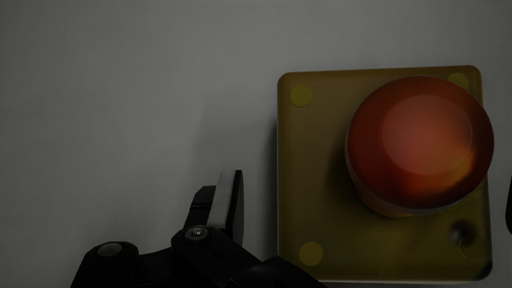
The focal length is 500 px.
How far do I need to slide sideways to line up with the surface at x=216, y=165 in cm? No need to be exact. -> left by 6
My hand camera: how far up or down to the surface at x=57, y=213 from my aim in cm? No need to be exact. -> down by 4
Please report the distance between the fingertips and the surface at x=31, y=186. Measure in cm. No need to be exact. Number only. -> 15
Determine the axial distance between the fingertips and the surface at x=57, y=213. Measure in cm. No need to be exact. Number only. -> 4
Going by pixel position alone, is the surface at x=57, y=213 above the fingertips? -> no
